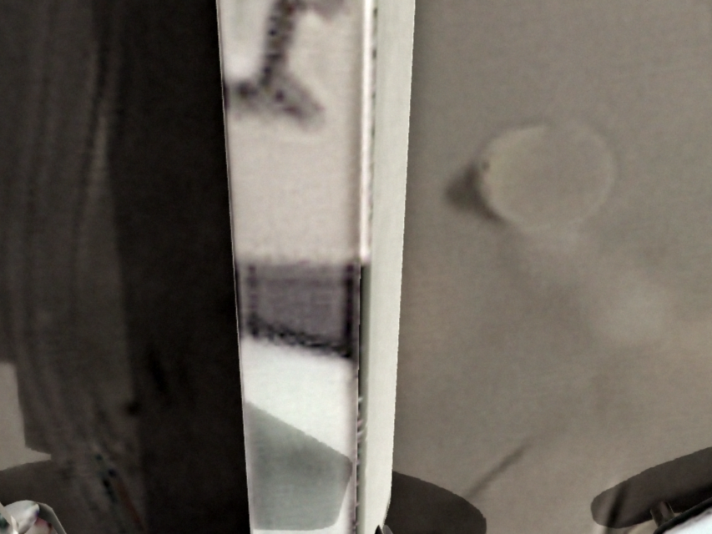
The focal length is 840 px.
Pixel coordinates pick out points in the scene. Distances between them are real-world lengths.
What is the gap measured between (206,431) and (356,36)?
0.263ft

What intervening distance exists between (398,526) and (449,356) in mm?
41

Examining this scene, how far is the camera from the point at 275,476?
117 mm

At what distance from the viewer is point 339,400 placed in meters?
0.112

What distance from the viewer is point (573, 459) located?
0.154m

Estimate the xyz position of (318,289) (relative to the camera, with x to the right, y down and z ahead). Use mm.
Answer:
(-5, 3, 104)

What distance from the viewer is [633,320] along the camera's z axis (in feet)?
0.452

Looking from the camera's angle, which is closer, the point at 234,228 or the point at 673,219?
the point at 234,228

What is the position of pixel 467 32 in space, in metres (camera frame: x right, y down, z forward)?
(0.015, -0.031, 0.111)

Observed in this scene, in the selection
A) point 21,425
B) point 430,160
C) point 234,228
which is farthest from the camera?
point 21,425

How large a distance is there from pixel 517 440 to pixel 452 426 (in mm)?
12

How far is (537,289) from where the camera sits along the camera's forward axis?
0.438 ft

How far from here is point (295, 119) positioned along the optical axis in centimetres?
9.3

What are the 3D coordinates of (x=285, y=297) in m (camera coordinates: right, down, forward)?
(-0.009, 0.004, 0.104)

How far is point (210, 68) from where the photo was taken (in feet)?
0.366

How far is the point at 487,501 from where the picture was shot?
0.518 ft

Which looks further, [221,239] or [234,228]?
[221,239]

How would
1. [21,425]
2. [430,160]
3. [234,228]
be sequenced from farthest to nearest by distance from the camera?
[21,425] → [430,160] → [234,228]

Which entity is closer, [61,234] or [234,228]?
[234,228]

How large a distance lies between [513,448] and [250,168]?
8.2 centimetres

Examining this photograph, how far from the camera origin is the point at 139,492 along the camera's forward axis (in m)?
0.151
